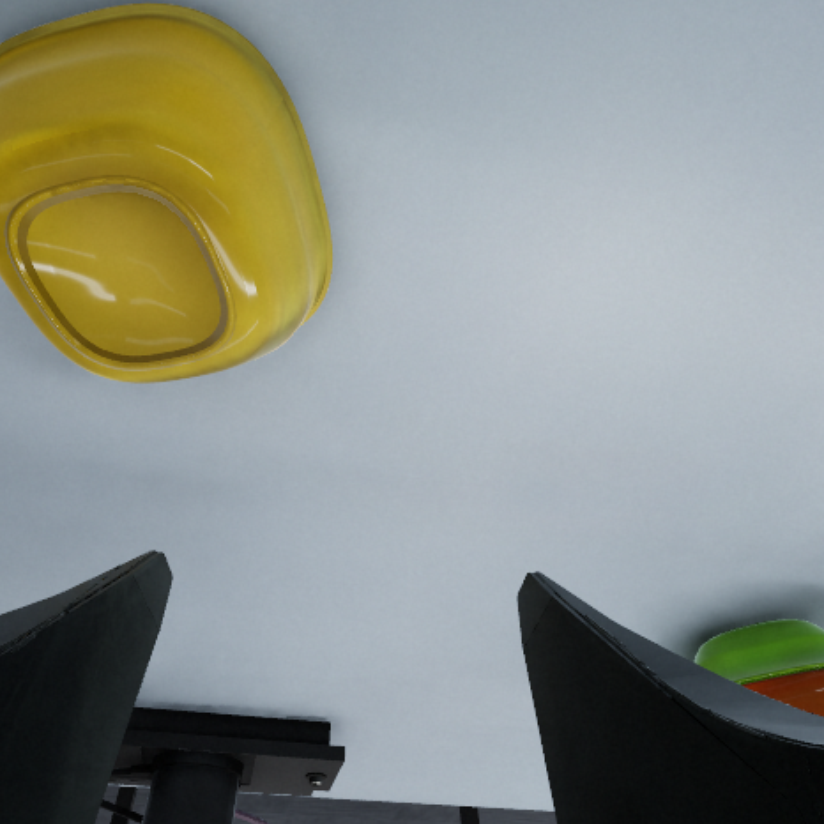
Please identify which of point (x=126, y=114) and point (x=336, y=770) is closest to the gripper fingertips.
point (x=126, y=114)

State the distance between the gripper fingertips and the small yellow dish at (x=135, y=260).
about 3.5 inches

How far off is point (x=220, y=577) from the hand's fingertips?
about 7.8 inches

